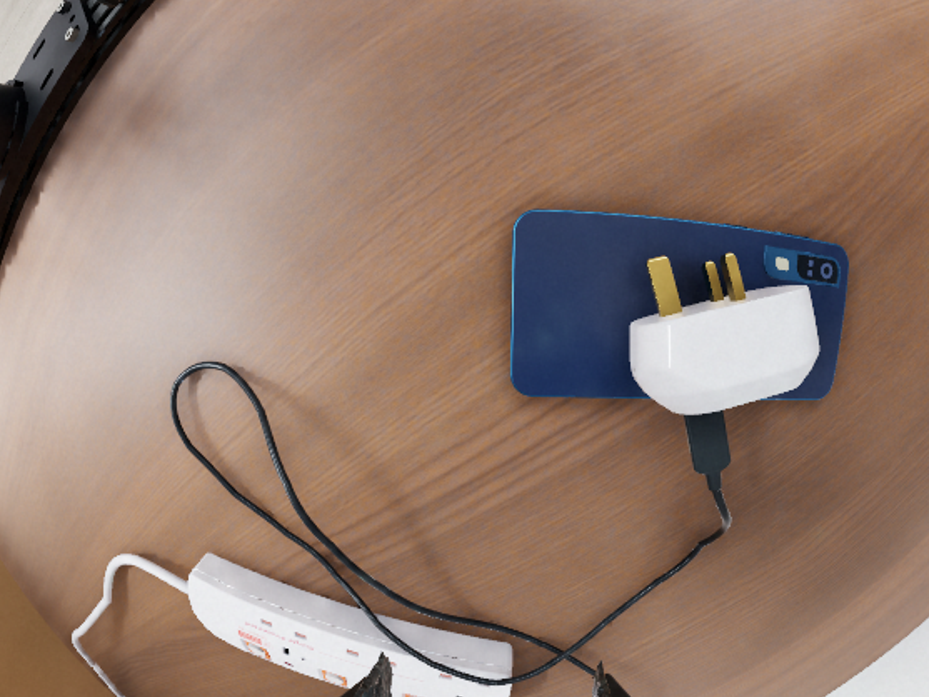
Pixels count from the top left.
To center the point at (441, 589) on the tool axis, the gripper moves 3.5 cm to the left and 5.1 cm down.
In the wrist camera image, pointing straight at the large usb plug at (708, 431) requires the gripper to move up.
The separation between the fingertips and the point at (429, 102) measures 20.8 cm.
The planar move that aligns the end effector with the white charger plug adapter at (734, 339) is 7.4 cm to the right and 9.1 cm up.
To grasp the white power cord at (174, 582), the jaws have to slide left.
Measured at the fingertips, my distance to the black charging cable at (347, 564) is 10.8 cm.
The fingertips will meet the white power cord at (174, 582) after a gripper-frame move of 22.1 cm to the left, 6.8 cm down and 10.3 cm forward.
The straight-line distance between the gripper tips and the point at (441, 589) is 13.3 cm.
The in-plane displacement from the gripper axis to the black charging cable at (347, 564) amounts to 7.0 cm to the left and 1.3 cm down.
